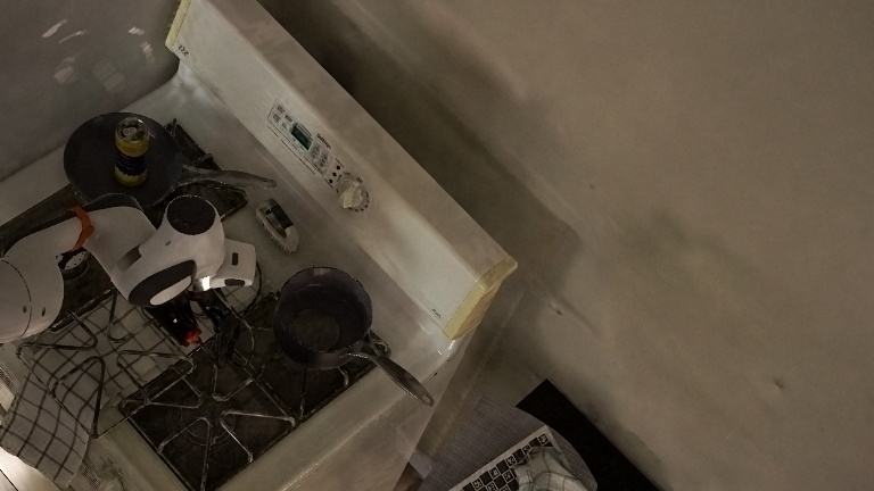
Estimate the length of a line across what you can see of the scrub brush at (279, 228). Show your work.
Physical size ≈ 10.8 cm
Endpoints: (262, 203), (295, 249)
Size in pixels = √((295 - 262)² + (249 - 203)²) = 57 px
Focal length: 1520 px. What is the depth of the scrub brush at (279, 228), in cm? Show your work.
Distance = focal length × physical size / size in pixels = 1520 × 10.8 / 57 = 288.0 cm
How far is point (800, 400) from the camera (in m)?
2.417
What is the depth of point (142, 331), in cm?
260.8
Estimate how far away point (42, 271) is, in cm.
202.2
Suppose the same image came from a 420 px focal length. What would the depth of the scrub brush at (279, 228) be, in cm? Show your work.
Distance = focal length × physical size / size in pixels = 420 × 10.8 / 57 = 79.6 cm
